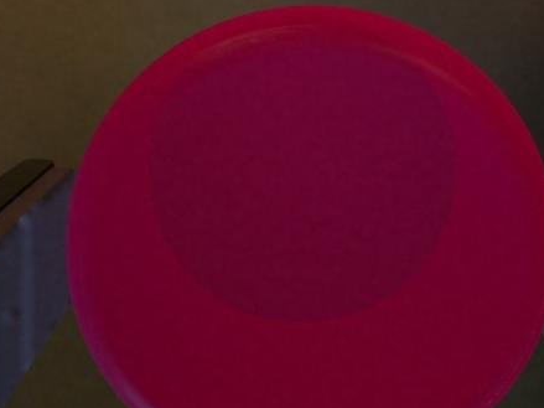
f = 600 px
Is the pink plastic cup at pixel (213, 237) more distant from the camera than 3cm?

yes

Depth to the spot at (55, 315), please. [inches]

approximately 3.1in

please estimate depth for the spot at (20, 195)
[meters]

approximately 0.075m

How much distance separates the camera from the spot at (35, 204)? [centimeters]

approximately 7.3cm

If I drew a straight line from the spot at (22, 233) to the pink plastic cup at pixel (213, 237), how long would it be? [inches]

approximately 0.9in

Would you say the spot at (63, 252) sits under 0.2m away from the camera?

yes

